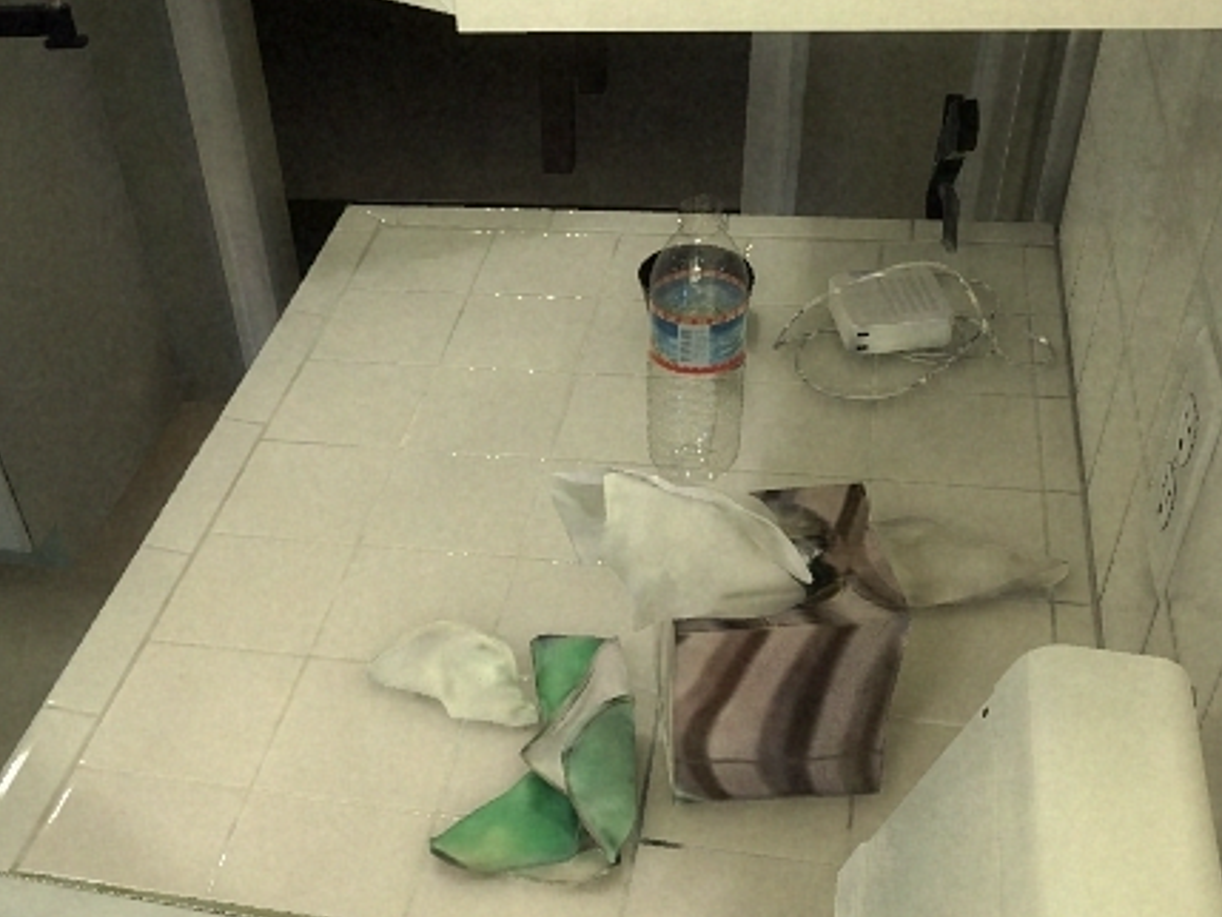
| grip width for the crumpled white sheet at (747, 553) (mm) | 63 |
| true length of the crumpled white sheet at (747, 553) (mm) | 105 |
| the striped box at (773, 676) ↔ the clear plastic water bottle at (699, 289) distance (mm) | 287 |
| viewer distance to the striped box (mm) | 708 |
